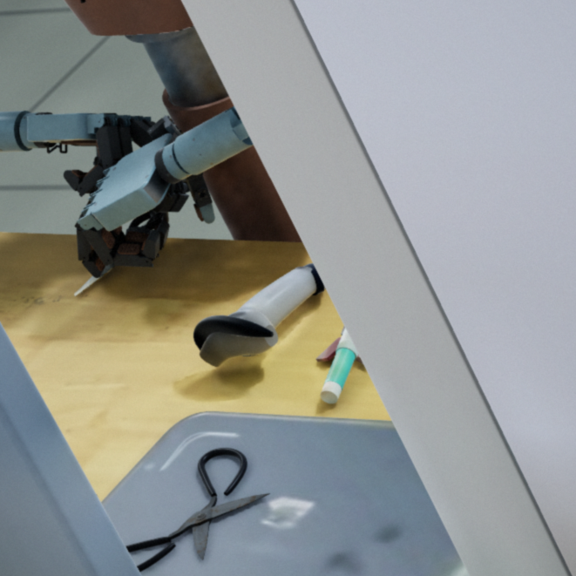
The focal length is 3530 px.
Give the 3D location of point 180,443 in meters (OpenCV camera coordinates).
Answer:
(-0.111, 0.162, 3.665)

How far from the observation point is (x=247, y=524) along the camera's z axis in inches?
136.77

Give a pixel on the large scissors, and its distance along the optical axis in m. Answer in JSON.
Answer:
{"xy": [201, 532], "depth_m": 3.491}

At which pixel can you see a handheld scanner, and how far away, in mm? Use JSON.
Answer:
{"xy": [230, 331], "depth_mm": 3733}

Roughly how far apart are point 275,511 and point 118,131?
758 millimetres

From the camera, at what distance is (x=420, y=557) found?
129.62 inches

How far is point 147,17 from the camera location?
400.8 cm

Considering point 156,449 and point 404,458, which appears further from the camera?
point 156,449

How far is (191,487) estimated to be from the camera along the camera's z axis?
140.98 inches

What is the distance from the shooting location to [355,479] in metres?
3.458

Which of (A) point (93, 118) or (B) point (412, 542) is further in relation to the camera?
(A) point (93, 118)

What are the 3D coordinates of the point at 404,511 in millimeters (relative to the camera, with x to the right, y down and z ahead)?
(112, 214, 3370)

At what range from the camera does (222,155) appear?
389.7 cm

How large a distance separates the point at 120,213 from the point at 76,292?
7.29 inches

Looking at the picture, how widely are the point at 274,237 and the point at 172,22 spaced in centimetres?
32.1

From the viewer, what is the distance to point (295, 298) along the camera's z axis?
12.416ft

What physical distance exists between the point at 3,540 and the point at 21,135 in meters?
1.073

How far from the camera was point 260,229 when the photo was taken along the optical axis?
417.1 cm
